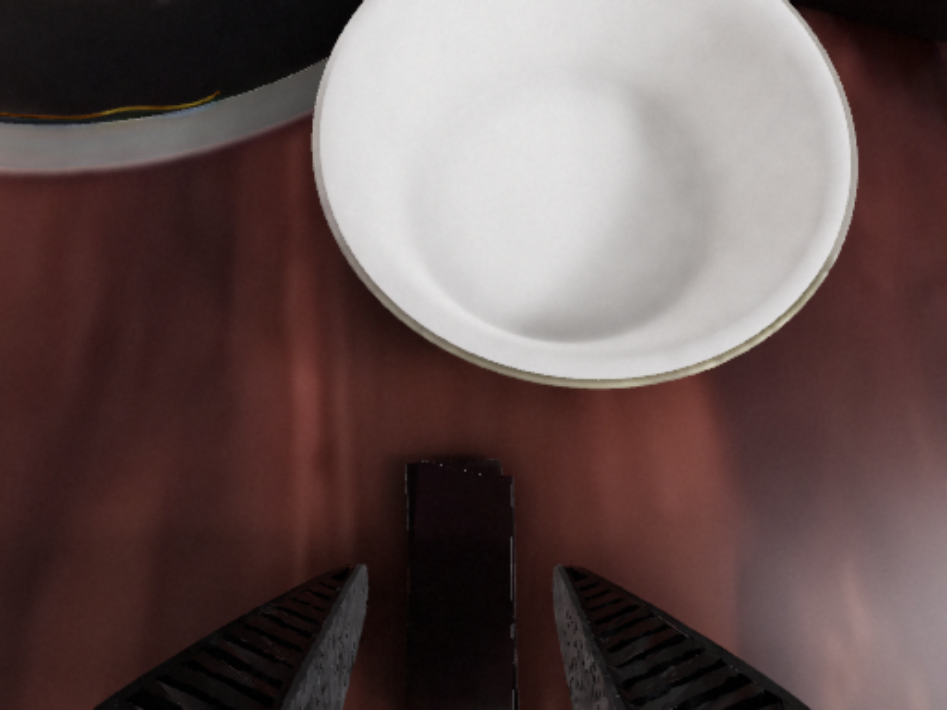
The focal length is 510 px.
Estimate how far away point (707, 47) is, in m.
0.12
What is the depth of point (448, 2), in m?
0.12
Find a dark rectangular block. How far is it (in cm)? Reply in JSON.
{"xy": [465, 638], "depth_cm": 11.3}
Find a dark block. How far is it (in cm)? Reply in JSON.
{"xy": [411, 494], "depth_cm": 12.2}
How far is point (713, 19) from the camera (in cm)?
11.8
